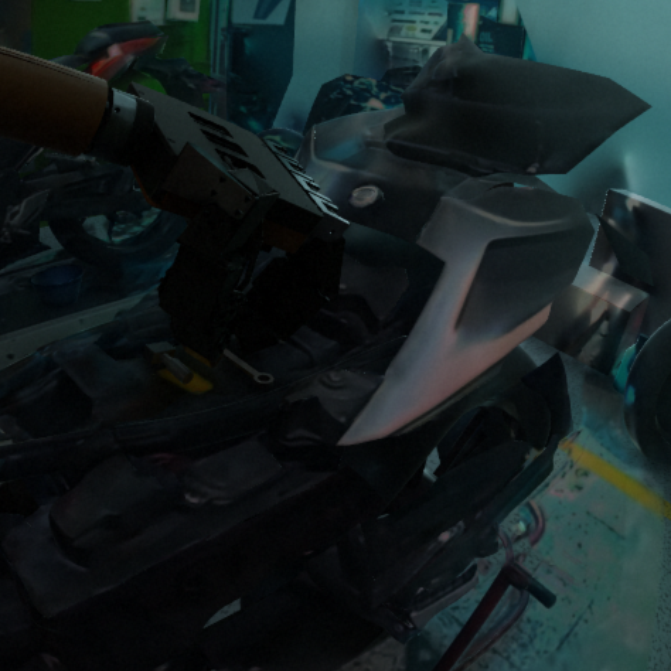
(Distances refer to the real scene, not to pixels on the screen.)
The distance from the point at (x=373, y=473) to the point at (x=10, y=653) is 0.431 metres.
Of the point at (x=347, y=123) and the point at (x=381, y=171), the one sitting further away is the point at (x=347, y=123).
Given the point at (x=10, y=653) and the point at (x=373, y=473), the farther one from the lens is the point at (x=373, y=473).
